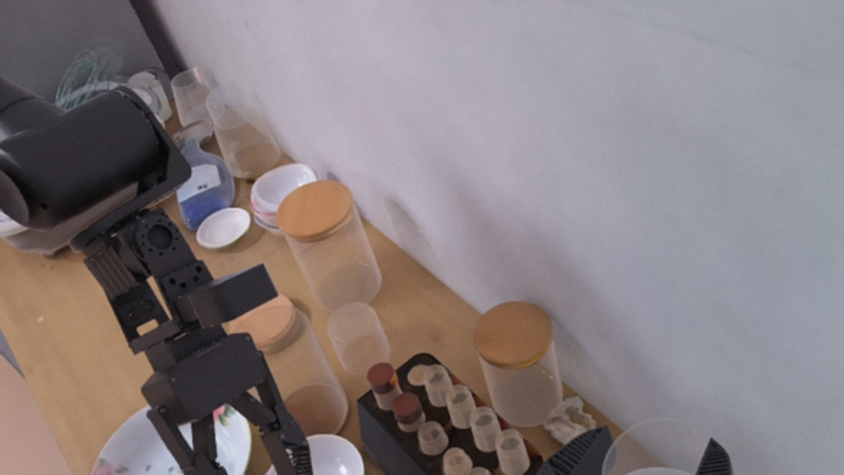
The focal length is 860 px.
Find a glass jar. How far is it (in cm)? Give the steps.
Position in the image: (519, 391)
Edge pixels: (489, 393), (560, 379)
Span in the image = √((560 - 489)² + (393 - 379)²) = 72 px
Actual span ≈ 8.0 cm
Depth = focal length · actual span / span in the image = 860 · 8.0 / 72 = 95.6 cm
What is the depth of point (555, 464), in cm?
52.7
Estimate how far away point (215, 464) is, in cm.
66.6
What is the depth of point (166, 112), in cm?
161.7
